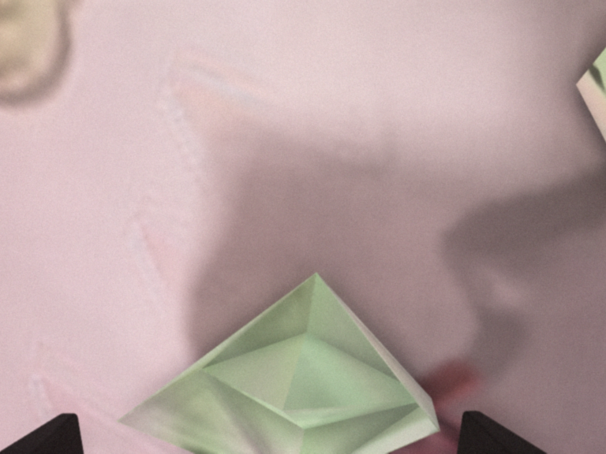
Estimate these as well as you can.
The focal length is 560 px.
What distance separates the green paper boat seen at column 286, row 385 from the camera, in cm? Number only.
11.7
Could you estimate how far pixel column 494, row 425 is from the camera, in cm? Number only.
9.8
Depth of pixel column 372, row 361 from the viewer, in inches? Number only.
5.1
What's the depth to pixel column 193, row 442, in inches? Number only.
4.7
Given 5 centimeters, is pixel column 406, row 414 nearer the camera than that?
no
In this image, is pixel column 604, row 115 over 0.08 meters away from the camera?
yes
